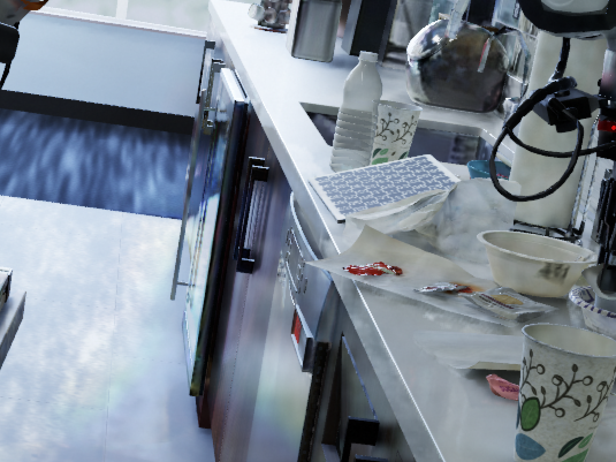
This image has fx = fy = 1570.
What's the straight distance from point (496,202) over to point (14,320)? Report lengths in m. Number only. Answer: 0.67
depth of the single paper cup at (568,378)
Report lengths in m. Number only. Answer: 1.31
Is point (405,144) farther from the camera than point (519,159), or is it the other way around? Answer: point (405,144)
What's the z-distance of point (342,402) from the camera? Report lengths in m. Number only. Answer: 2.04
